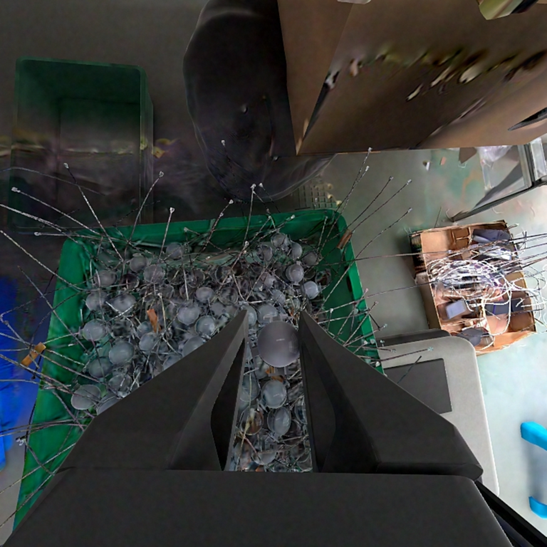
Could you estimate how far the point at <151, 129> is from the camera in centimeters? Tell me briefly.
About 73.8 centimeters.
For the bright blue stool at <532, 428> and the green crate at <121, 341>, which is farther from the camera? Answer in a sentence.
That's the bright blue stool.
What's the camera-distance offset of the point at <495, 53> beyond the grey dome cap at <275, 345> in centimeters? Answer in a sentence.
The point at <495, 53> is farther by 13.2 centimeters.
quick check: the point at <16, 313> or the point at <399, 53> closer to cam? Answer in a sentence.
The closer one is the point at <399, 53>.
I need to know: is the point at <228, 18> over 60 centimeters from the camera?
no
